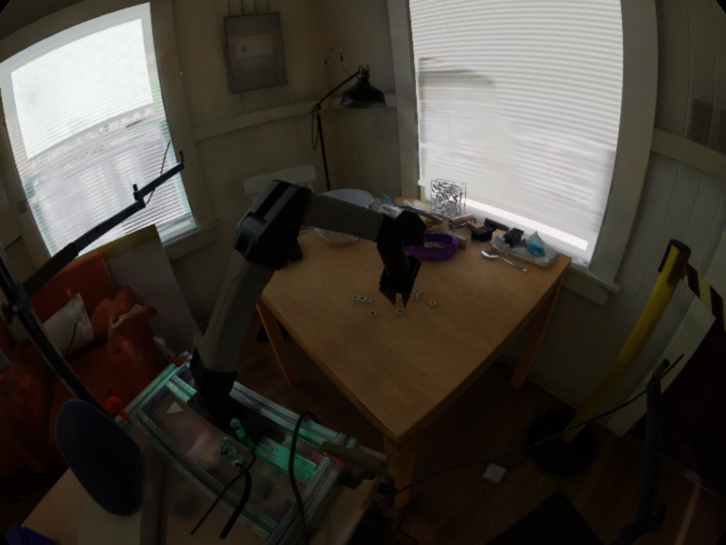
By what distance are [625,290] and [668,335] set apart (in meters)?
0.265

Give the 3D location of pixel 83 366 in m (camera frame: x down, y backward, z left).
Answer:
(0.457, -1.004, 1.357)

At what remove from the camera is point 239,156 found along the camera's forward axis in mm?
1573

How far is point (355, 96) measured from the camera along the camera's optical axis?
42.81 inches

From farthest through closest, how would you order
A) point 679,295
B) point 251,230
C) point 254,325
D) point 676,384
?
point 254,325
point 676,384
point 679,295
point 251,230

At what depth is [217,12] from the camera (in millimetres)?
1091

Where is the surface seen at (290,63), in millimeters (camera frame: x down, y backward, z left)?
(-1232, -1493, 427)

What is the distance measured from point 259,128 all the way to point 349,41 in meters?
0.719

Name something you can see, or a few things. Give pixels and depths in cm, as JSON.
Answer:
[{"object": "lamp", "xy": [358, 98], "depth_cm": 108.7}, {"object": "metal rose napkin holder", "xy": [451, 203], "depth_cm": 123.4}, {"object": "yellow pole", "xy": [543, 430], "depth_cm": 107.6}]

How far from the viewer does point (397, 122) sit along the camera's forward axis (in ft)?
4.654

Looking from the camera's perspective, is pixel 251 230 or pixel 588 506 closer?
pixel 251 230

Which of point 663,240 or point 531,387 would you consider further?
point 531,387

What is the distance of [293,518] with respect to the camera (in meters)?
0.366

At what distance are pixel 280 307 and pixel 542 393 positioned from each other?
1310 mm

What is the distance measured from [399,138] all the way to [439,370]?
1.196 meters

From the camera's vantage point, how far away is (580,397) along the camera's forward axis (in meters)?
1.141

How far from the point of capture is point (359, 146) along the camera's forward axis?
5.696 feet

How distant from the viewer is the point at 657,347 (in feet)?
2.496
